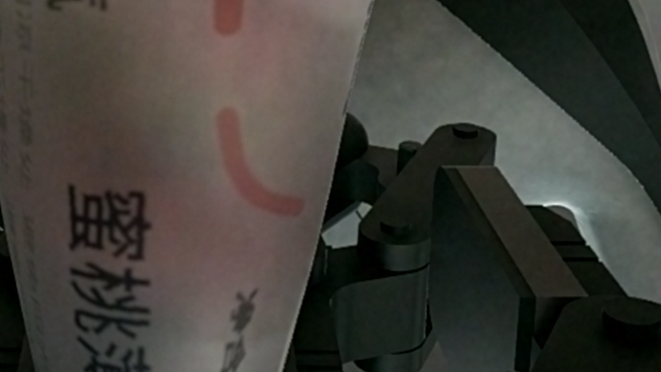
| tool-frame planar fingertip move to the point at <374, 321> | right 3.2 centimetres, down 3.0 centimetres |
| fingertips → the point at <500, 10> | 24.9 centimetres |
| jaw tips to the point at <535, 15> forward along the gripper's axis | 22.2 centimetres |
| TCP to the point at <374, 321> along tool axis | 3.4 centimetres |
